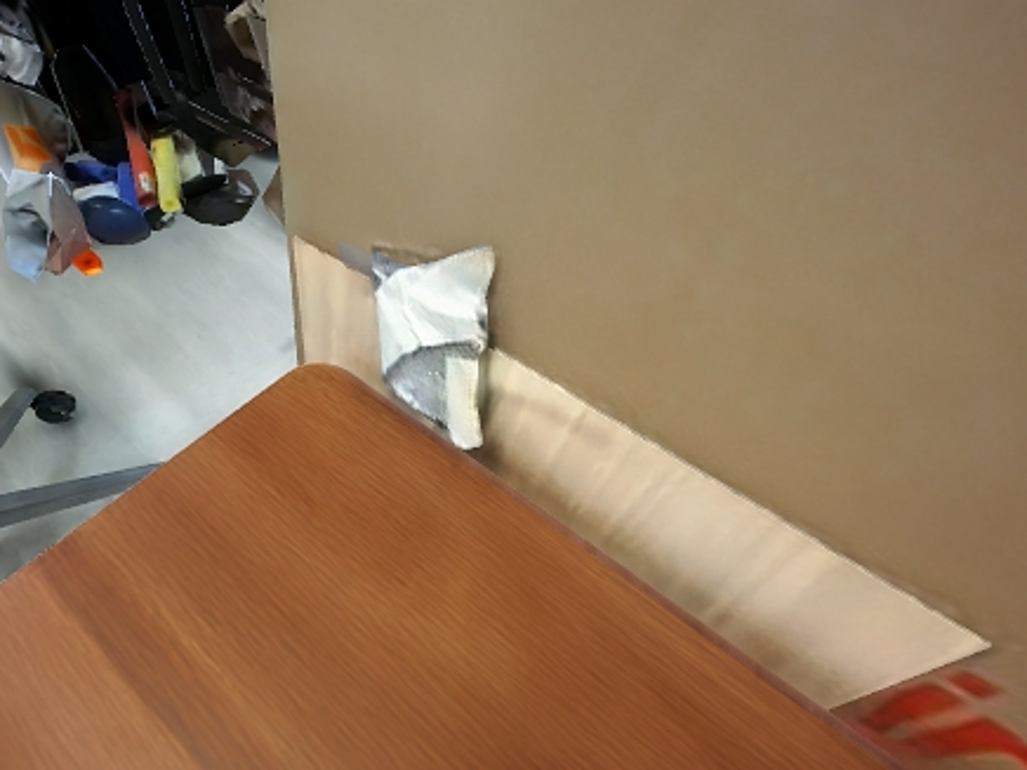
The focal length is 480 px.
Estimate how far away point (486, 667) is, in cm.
11.6
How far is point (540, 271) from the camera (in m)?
0.120
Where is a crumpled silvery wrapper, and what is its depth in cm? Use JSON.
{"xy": [441, 330], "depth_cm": 14.2}
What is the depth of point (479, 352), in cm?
13.8
